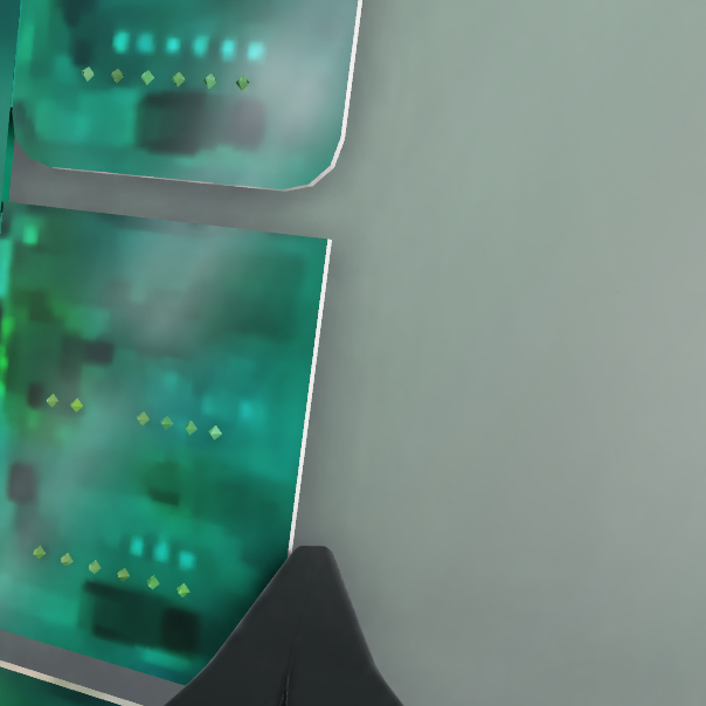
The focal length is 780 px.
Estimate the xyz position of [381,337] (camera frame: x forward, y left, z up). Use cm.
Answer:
(10.4, -0.4, 0.2)

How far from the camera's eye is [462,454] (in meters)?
0.10

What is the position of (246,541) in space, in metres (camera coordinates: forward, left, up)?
(0.101, 0.014, -0.024)

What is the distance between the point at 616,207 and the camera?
95 millimetres

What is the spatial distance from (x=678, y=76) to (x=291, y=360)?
0.06 metres

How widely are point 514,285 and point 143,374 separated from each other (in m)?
0.05

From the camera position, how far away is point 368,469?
0.11 metres

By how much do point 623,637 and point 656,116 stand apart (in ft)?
0.21

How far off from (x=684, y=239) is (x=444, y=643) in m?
0.06

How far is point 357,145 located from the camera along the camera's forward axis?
104mm

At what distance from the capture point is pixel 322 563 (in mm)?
93

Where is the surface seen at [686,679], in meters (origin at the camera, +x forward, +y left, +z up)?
(0.095, -0.041, -0.040)

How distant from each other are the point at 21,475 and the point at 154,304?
3.2 centimetres

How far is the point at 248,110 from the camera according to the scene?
3.88 inches

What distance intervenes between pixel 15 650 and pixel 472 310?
90mm

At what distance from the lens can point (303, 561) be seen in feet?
0.31

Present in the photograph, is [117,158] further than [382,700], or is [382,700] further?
[117,158]

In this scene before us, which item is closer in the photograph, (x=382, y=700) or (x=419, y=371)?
(x=382, y=700)

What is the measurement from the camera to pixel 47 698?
0.11 metres

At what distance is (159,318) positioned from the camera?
0.10m
